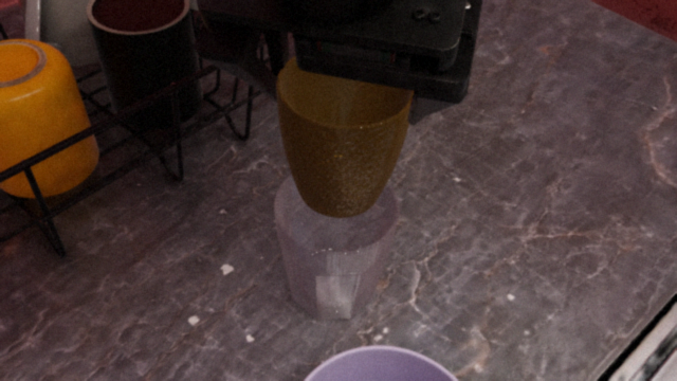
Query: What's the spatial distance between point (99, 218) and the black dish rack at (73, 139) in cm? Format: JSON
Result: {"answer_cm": 12.9}
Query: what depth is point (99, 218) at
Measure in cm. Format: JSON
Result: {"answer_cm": 49.0}
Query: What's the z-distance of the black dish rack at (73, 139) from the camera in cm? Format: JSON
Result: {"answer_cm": 37.7}
